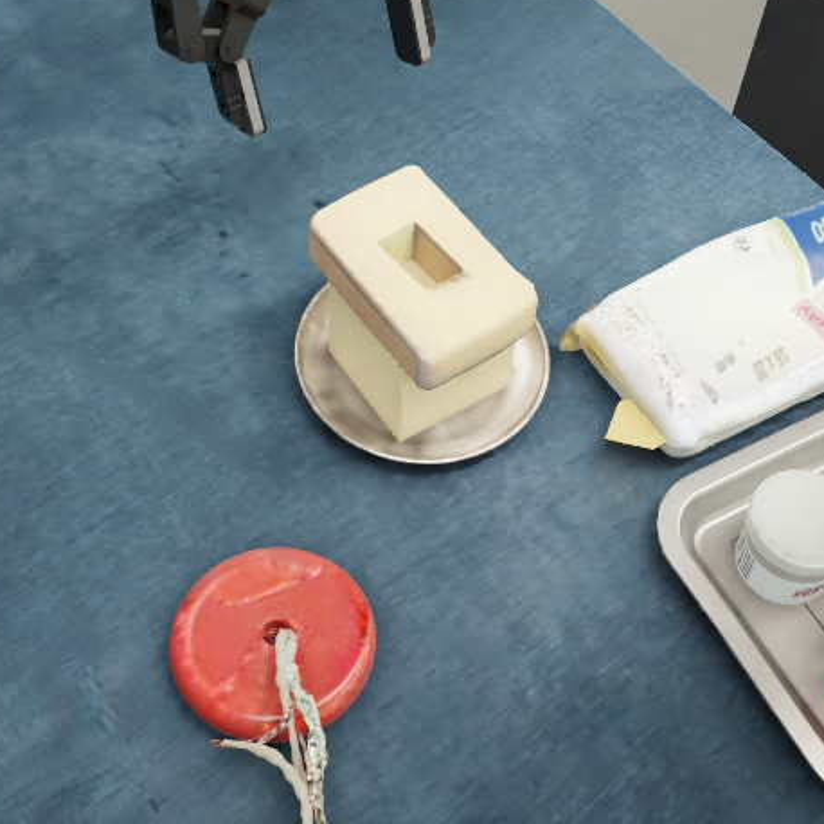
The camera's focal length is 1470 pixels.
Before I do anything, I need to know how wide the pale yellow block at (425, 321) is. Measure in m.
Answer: 0.073
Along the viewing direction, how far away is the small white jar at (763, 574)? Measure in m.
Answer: 0.708
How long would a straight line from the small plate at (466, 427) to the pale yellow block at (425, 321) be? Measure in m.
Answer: 0.104
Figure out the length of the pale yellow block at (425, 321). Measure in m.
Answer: 0.111
